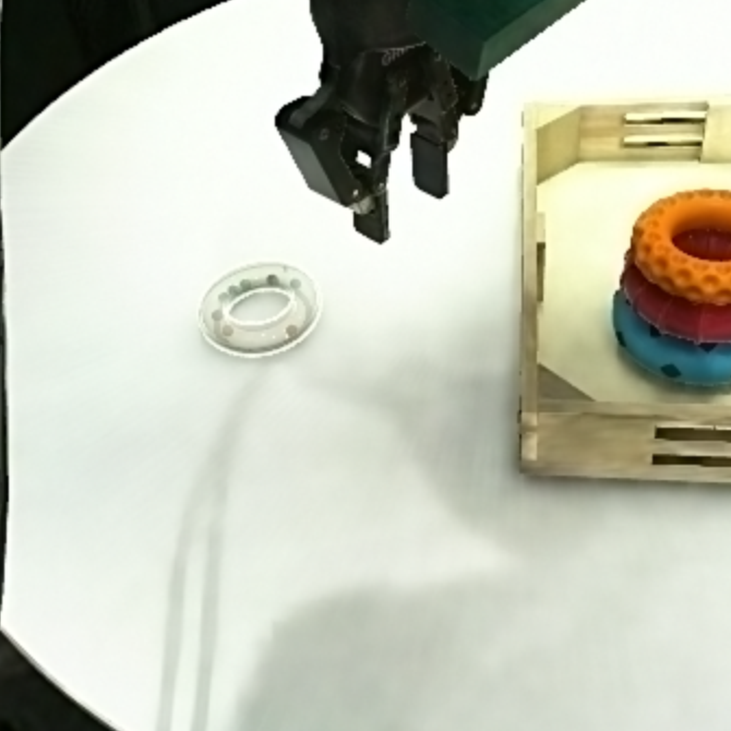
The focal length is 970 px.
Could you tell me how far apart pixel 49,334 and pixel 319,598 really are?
Around 289mm
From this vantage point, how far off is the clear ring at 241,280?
Around 659mm
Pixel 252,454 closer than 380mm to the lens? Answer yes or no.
No
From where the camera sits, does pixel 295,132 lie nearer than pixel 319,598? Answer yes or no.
Yes
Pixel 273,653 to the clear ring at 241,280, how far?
Around 263mm
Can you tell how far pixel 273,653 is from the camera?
Around 491mm
